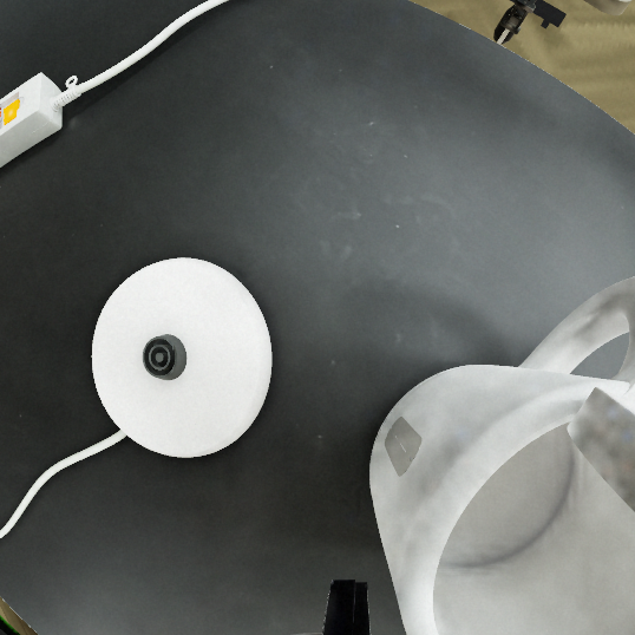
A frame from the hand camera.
> dist the power strip cable seen at (155, 43) to the white electric kettle seen at (621, 482) (cm)? A rough figure will do. Leave out the unit.
41
> The white electric kettle seen at (621, 482) and the power strip cable seen at (155, 43): which is further from the camera?
power strip cable
> Which is nearer to the camera, would you say: the white kettle power cord seen at (24, 502) or the surface at (548, 600)?
surface at (548, 600)
> When you look at this picture and think about how far things are from the camera, which would you say is nearer, the surface at (458, 433) or the surface at (107, 118)?
surface at (458, 433)
> is the surface at (349, 600) nearer to camera compared to the surface at (353, 340)
Yes.
> Tell me how far into the scene the surface at (237, 471) sits, measured from the camera. Give it in cm. A rough figure will do. Leave out the unit.
27
